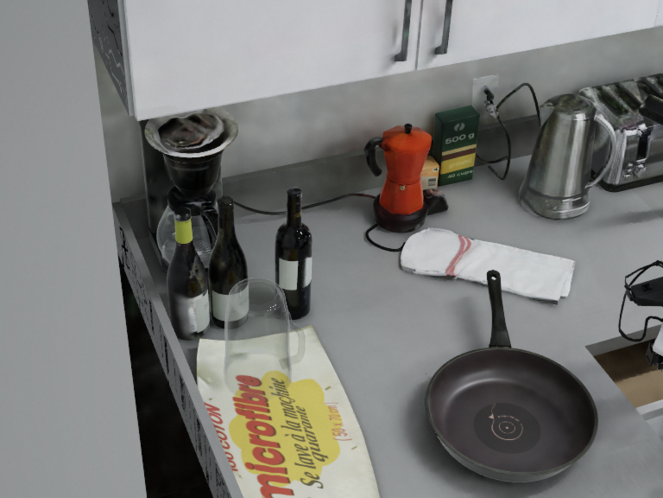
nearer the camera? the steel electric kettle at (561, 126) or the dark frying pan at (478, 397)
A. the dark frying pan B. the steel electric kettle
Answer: A
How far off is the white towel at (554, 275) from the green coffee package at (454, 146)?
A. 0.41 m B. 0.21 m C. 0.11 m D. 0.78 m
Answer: A
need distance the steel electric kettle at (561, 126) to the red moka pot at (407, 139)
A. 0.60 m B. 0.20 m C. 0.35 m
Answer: C
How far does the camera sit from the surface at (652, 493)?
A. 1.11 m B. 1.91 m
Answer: B
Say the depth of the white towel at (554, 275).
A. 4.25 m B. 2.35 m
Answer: B
